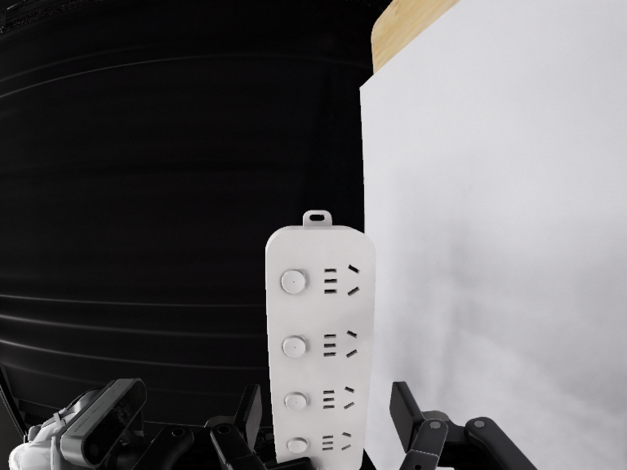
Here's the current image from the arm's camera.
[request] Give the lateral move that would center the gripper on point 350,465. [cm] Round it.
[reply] Right 2 centimeters
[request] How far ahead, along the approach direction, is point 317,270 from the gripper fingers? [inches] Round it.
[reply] 1 inch
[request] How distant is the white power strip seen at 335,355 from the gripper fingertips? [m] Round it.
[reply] 0.03 meters
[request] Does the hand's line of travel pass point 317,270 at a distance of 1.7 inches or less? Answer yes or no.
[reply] No
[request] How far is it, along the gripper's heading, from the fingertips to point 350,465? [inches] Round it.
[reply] 1 inch
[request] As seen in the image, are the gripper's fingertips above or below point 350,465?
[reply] Above
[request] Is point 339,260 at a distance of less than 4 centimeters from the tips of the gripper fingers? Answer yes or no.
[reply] No
